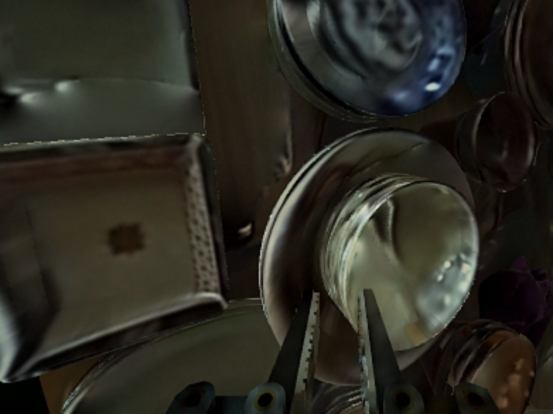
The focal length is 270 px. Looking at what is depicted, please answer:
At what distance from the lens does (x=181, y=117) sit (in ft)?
0.615

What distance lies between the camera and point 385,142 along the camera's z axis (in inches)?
6.93

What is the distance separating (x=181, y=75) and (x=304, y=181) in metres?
0.102

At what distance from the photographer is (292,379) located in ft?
0.330

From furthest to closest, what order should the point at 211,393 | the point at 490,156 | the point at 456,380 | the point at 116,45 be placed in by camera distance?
the point at 456,380
the point at 490,156
the point at 116,45
the point at 211,393

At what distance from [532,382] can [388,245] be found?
30.3 cm

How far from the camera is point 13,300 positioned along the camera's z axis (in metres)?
0.182

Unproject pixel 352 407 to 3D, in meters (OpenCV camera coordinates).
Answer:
(0.070, 0.156, 0.242)

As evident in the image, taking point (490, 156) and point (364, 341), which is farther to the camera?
point (490, 156)

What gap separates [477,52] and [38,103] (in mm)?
404

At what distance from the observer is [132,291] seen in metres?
0.198

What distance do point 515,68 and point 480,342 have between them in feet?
0.937

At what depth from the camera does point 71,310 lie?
194 mm

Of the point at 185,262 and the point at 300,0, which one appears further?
the point at 185,262

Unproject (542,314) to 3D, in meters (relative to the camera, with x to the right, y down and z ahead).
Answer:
(0.387, 0.156, 0.337)

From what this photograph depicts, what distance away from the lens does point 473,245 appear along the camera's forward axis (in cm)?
18.0

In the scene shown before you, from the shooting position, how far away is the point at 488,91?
0.844ft
